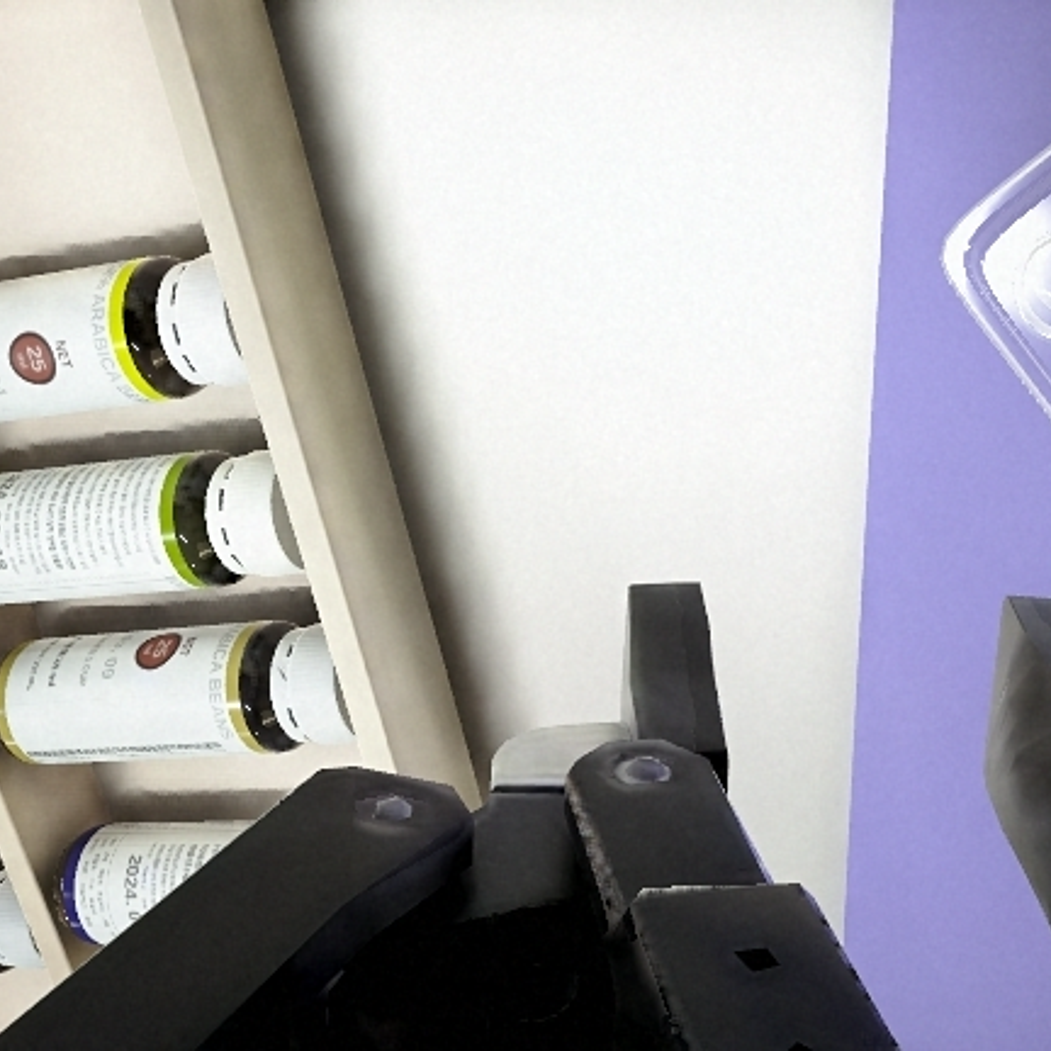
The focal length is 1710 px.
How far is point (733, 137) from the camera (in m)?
0.261
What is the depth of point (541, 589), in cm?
30.4
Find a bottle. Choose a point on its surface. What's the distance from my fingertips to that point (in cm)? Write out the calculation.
Where the fingertips would meet: at (836, 676), depth ~ 17.4 cm
Bottle: at (96, 526), depth ~ 29.7 cm
Ahead = object depth - fingertip depth = 29.7 - 17.4 = 12.3 cm
Right of the fingertips ~ -11.3 cm
Down from the fingertips ~ -1.5 cm
Distance = sqrt(ahead**2 + right**2 + down**2) = sqrt(12.3**2 + (-11.3)**2 + (-1.5)**2) = 16.8 cm
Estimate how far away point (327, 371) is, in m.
0.284
